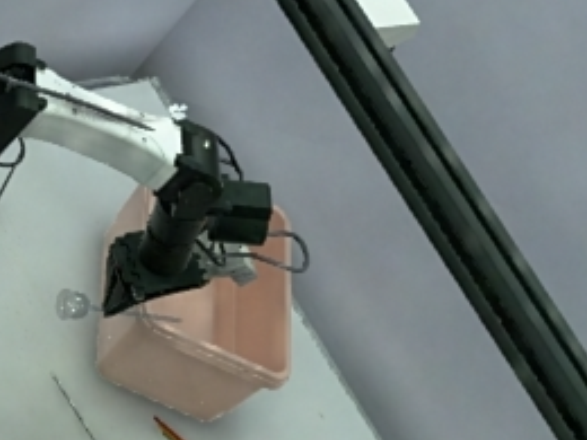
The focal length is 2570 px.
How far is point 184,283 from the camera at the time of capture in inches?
110.86

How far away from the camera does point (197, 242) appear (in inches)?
109.25

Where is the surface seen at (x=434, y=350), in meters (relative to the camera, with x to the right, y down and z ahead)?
(0.180, 0.168, 3.303)

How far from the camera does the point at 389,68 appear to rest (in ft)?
6.548

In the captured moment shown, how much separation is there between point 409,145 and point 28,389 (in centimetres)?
114.8

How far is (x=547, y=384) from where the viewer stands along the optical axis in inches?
75.76

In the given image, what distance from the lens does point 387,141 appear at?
1985 millimetres

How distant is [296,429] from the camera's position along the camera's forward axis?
3.252 m

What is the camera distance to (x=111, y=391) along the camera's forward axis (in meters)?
3.090

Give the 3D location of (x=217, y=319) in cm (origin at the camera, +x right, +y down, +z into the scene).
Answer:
(-9.6, 12.6, 326.5)

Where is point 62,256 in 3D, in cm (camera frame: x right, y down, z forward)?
(-28.7, 4.5, 317.9)

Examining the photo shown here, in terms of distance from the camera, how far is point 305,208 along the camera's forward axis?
3.403 meters

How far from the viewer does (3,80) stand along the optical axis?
2558 mm
